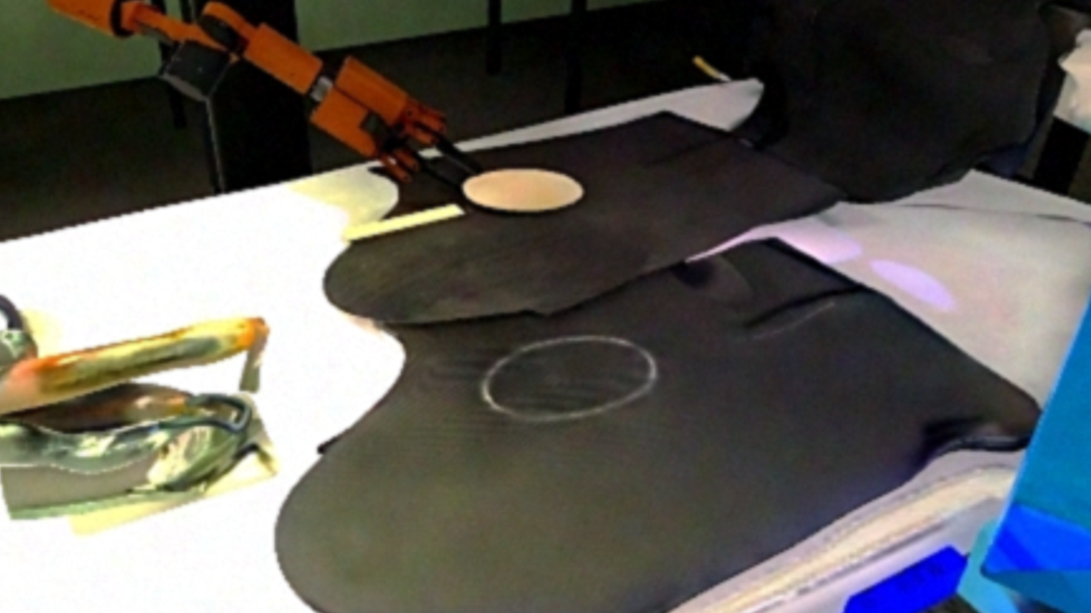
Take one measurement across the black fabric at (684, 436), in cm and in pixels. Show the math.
Physical size ≈ 61.1 cm
Edges: (274, 531), (987, 367)
Apparent size = √((987 − 274)² + (531 − 367)²) = 732 px
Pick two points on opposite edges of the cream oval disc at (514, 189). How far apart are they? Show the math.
Physical size ≈ 15.0 cm
Edges: (464, 189), (581, 189)
Apparent size = 581 − 464 = 117 px
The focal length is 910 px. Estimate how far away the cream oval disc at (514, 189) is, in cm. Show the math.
Depth = focal length × physical size / apparent size = 910 × 15.0 / 117 = 116.7 cm
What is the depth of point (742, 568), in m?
0.634
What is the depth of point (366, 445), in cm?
74.4
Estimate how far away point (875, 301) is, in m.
0.873
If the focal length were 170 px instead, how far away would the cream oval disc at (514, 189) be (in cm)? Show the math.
Depth = focal length × physical size / apparent size = 170 × 15.0 / 117 = 21.8 cm
